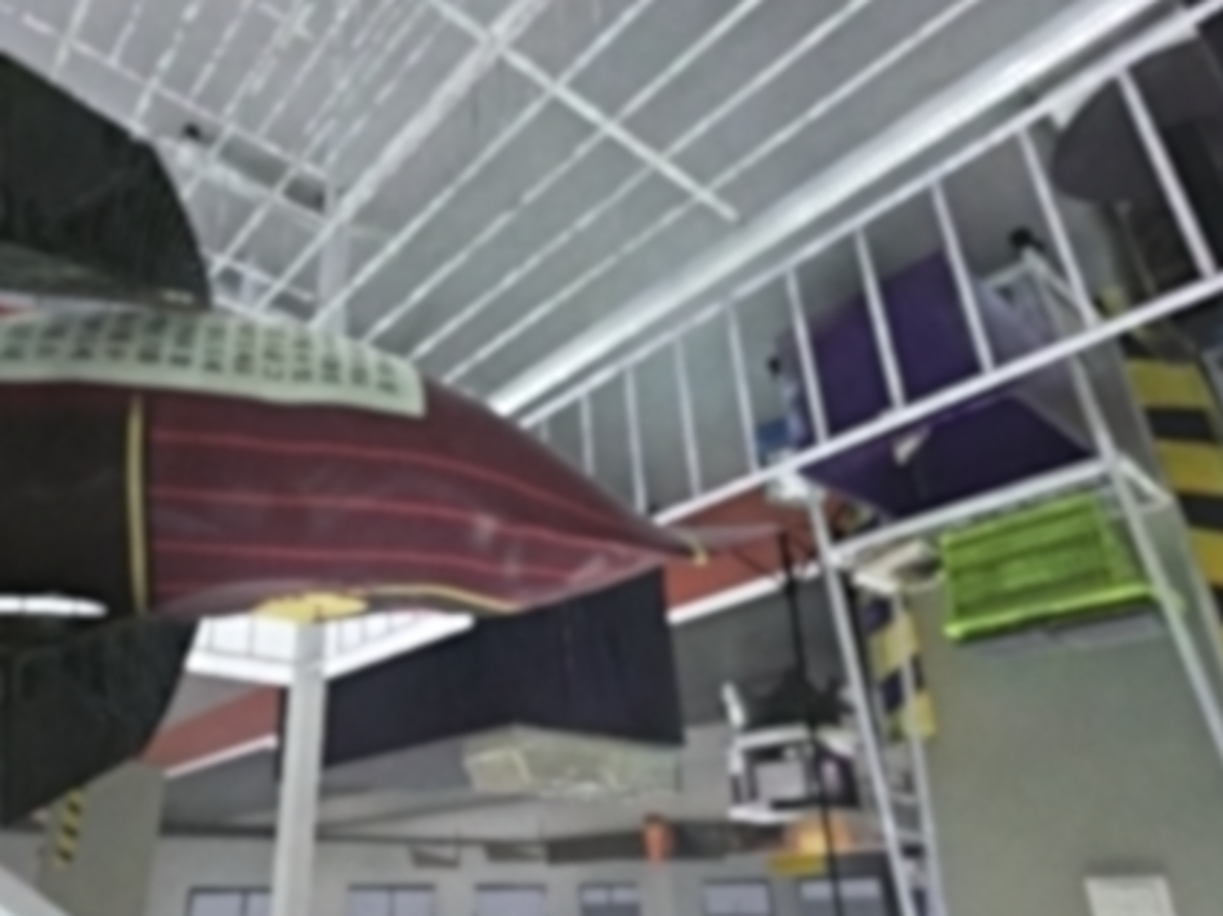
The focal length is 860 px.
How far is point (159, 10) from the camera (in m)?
1.133
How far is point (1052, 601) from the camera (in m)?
1.434
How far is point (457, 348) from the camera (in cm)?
184.4
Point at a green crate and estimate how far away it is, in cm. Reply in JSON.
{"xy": [1055, 587], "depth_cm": 144.7}
